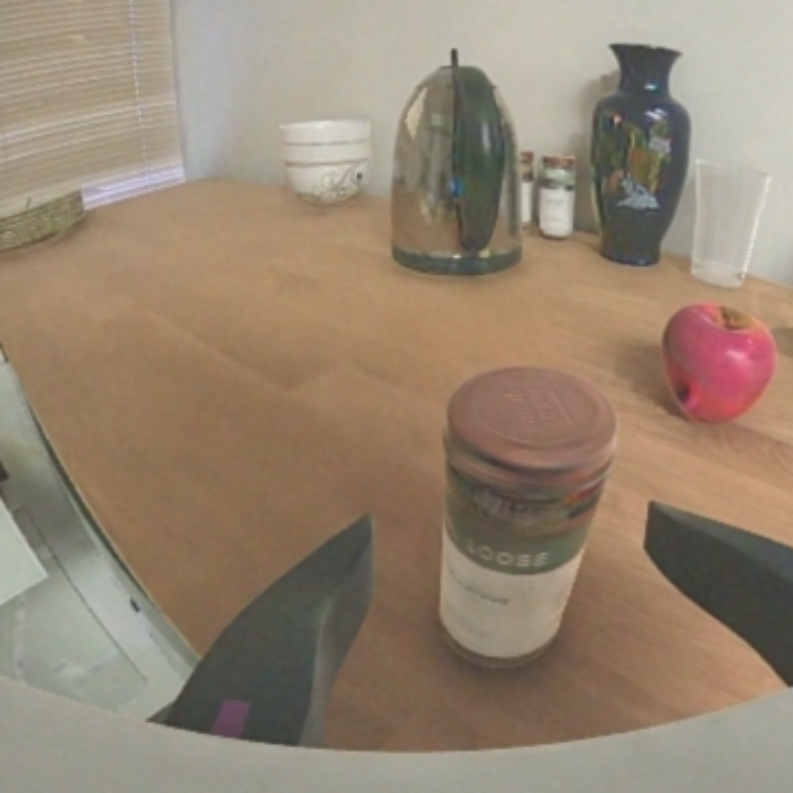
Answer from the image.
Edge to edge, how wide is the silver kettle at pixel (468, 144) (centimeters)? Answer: 13.5 cm.
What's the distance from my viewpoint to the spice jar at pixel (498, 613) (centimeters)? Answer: 14.9 cm.
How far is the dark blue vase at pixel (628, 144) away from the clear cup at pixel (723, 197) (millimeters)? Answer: 116 mm.
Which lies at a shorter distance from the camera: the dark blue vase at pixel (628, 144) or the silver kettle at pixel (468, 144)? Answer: The silver kettle.
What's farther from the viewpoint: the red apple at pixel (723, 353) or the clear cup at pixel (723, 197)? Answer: The clear cup.
